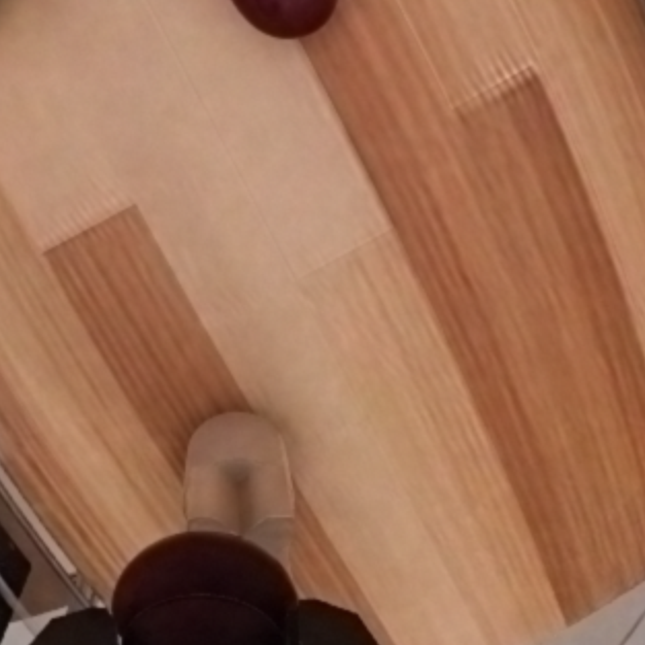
Check which of the point at (x=192, y=132) and the brown toy tree seen at (x=235, y=590) is farther from the camera.
The point at (x=192, y=132).

Quick one: depth of the point at (x=359, y=225), in inches?
7.4 inches.

How far into the scene is the point at (x=258, y=147), counting from the camera, in inches?
7.0 inches.

Which is at less depth: the point at (x=505, y=530) or the point at (x=615, y=170)?
The point at (x=615, y=170).

How far does the point at (x=299, y=192) lie from the point of view of this shot, in inches?
7.2 inches.

Give me the direct distance from the brown toy tree seen at (x=235, y=590) to the point at (x=505, y=530). Report lengths in inches.
5.6 inches.

From this vantage point, how far off is the point at (x=439, y=116), in inches?
7.2 inches.

